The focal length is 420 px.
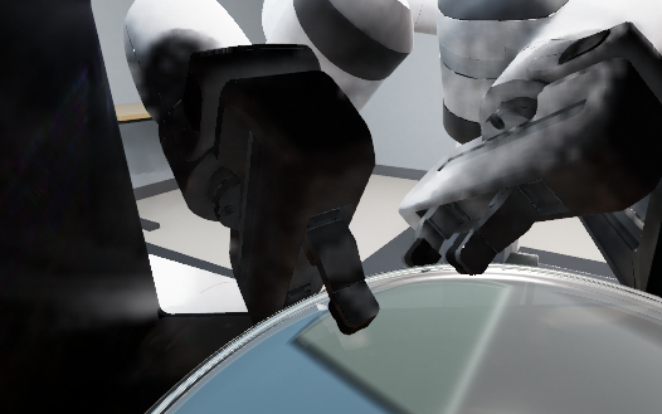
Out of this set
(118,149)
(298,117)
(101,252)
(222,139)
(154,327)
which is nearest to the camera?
(298,117)

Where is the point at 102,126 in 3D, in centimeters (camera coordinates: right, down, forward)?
(-14.6, -5.2, 29.9)

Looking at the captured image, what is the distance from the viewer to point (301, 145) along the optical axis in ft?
0.551

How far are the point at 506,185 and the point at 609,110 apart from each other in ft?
0.201

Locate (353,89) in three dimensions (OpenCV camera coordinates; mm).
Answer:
(19, -91, 332)

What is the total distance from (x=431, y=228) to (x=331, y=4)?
168 millimetres

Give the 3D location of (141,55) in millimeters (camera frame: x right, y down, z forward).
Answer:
(-120, -98, 295)

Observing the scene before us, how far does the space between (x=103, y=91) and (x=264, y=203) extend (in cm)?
15.9

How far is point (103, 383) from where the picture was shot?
292 mm

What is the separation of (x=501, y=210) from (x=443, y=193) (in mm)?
69

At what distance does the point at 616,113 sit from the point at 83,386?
322 millimetres

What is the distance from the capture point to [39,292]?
0.243 metres

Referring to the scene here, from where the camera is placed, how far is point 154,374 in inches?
11.80

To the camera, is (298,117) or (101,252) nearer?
(298,117)

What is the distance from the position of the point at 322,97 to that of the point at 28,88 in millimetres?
158

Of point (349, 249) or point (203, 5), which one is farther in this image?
point (203, 5)

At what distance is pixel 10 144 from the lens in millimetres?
228

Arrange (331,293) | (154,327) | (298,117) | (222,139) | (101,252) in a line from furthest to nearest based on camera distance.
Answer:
(154,327) > (101,252) > (222,139) > (331,293) > (298,117)

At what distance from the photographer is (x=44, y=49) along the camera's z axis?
25.1 centimetres

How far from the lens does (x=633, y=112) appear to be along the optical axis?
0.170m

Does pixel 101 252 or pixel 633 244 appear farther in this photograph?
pixel 633 244

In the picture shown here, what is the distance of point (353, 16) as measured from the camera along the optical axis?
11.49 inches

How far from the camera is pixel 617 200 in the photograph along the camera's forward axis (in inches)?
6.61
